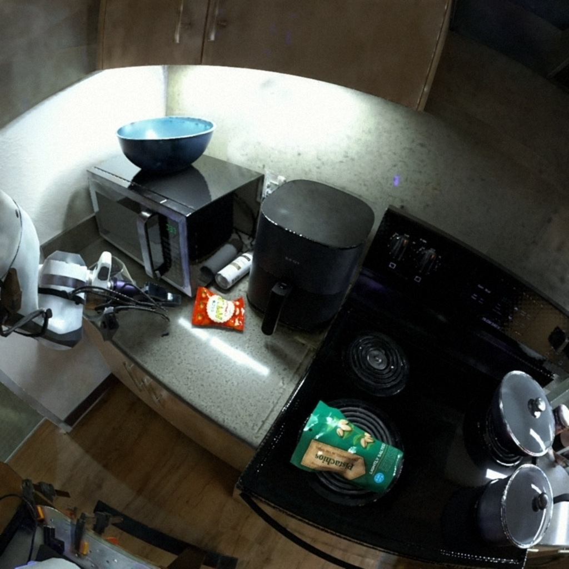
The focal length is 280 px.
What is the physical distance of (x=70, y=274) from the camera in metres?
0.396

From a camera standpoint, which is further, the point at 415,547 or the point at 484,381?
the point at 484,381

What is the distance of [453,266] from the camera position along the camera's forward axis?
1.941 ft

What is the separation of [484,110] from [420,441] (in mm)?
767

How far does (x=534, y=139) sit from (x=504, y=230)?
255 mm

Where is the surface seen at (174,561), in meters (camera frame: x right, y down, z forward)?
(-0.314, 0.793, 0.482)

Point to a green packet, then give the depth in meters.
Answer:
(374, 455), 0.433 meters

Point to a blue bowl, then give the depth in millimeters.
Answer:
[178, 135], 784 millimeters

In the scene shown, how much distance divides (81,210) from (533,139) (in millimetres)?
1314

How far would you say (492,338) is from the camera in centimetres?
64.3

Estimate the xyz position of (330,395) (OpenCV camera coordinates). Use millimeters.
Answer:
(99, 241, 573)

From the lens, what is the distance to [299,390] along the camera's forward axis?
56.0 cm

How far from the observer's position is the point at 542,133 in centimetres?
38.6

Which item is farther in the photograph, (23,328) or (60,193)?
(60,193)

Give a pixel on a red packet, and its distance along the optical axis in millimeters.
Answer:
(226, 314), 715 millimeters

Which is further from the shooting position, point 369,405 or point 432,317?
point 432,317

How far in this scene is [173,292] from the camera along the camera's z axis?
767 mm

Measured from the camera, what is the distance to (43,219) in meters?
0.632

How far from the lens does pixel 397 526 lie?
371 mm

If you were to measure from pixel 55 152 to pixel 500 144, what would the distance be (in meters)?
1.178

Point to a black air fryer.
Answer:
(311, 273)
